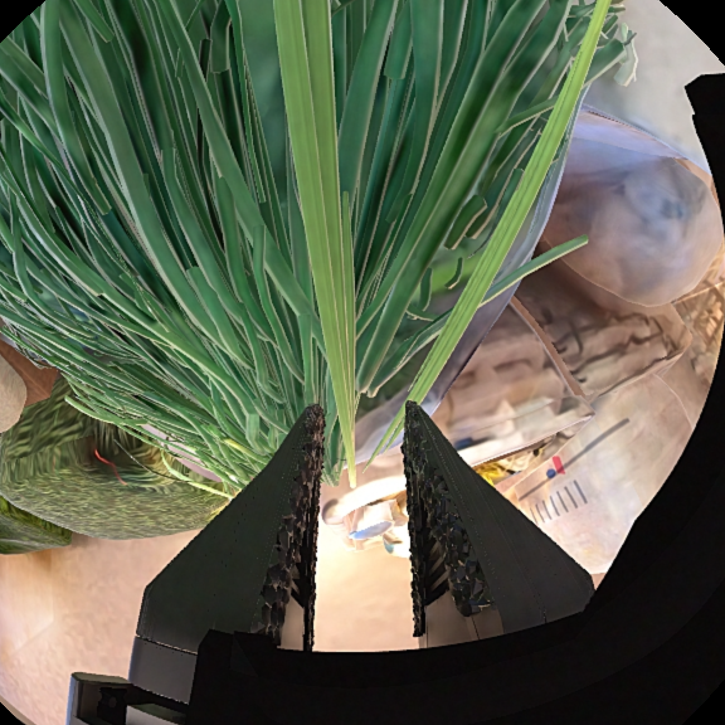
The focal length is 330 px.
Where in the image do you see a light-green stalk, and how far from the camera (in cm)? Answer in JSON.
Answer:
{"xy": [516, 218], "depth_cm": 9.6}

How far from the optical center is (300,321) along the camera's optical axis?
130 mm

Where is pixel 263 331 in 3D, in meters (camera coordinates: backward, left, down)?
(-0.137, 0.042, -0.013)

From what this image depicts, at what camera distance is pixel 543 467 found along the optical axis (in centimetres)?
73.8

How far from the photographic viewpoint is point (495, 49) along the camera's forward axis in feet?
0.224

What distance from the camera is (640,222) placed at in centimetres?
42.0

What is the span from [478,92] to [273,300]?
0.114m

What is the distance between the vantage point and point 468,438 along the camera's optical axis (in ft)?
1.448

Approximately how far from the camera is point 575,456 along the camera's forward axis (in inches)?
22.88

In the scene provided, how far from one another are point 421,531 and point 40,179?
0.171 m

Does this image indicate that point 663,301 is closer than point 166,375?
No

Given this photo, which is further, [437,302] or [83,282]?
[437,302]

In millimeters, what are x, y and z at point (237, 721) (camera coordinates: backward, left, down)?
(-10, 7, 22)

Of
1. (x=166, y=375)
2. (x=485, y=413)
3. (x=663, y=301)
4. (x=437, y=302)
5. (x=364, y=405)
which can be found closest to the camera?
(x=166, y=375)

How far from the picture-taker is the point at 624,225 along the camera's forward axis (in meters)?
0.445

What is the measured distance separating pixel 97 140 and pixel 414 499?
0.146 meters

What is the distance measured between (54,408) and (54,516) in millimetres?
389

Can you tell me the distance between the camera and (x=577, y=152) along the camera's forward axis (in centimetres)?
48.4
